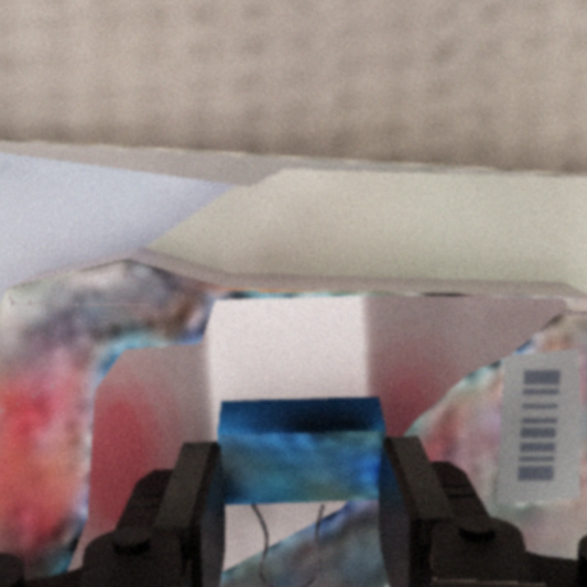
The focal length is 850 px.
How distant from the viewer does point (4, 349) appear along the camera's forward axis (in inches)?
6.31

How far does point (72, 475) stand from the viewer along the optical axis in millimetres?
165

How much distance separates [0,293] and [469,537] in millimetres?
115

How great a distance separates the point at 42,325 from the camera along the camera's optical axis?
0.523ft

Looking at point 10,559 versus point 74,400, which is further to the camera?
point 74,400

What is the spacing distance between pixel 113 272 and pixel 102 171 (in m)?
0.03

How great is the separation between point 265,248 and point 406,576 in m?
0.08

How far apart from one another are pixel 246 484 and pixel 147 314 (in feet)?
0.12

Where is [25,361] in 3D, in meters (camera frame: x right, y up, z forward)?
(-0.049, -0.012, 0.161)

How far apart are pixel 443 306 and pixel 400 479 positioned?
39 mm

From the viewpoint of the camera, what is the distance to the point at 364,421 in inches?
6.01

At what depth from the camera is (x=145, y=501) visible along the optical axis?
0.453 ft

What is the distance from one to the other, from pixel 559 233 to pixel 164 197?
85mm

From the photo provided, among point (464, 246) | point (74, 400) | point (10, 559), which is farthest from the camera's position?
point (464, 246)

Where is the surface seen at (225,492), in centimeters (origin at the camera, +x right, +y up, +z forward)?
(-1.2, -3.6, 15.9)

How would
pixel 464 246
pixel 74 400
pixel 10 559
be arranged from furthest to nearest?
1. pixel 464 246
2. pixel 74 400
3. pixel 10 559

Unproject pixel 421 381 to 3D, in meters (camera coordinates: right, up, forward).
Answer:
(0.024, -0.017, 0.162)

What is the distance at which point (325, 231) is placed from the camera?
0.18 m

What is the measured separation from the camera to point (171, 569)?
10.6 centimetres

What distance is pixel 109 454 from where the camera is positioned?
6.45 inches

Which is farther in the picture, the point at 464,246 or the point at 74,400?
the point at 464,246

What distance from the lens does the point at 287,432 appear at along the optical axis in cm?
15.0
